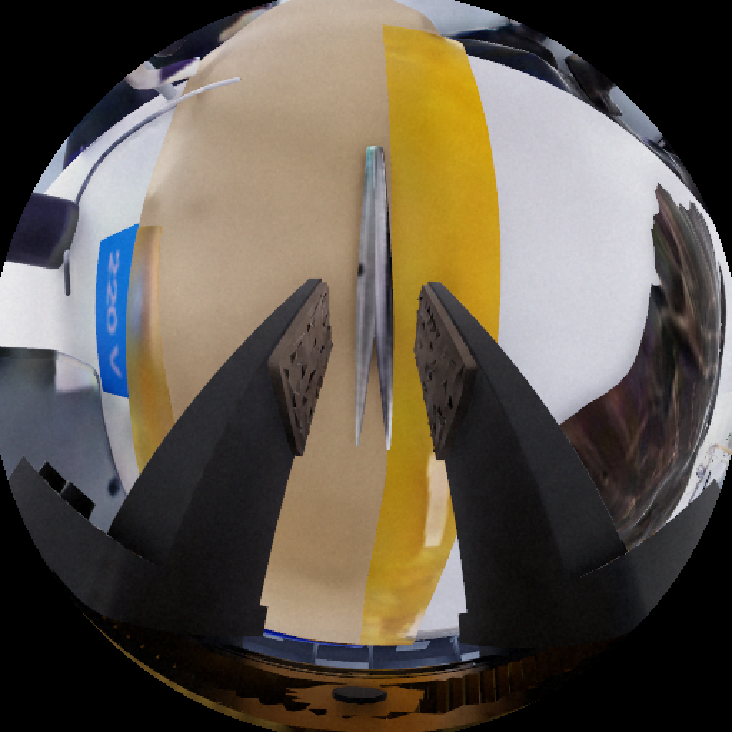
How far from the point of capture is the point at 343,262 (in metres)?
0.11

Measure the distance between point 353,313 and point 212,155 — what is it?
131mm

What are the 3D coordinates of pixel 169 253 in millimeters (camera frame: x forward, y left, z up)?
(107, 111, 63)

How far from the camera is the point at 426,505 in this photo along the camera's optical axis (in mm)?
126

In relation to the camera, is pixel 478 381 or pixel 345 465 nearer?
pixel 478 381

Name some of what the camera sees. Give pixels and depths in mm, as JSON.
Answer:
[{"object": "long metal tweezers", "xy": [373, 308], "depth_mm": 108}, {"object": "blue card", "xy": [112, 286], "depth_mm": 113}]

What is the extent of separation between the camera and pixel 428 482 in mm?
123

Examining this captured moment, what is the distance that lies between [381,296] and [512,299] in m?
0.07

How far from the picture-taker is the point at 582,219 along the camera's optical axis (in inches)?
3.91

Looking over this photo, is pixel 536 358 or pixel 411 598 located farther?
pixel 411 598

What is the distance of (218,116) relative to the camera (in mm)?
89

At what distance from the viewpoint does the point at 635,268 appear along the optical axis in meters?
0.10

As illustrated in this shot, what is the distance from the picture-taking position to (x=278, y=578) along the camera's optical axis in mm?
148

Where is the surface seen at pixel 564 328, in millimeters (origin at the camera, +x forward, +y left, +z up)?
(112, -109, 21)

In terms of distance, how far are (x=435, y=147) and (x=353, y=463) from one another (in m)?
0.16

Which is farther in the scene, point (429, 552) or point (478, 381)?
point (429, 552)

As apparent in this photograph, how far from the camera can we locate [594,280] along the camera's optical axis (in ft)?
0.35

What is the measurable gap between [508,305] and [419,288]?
0.154ft
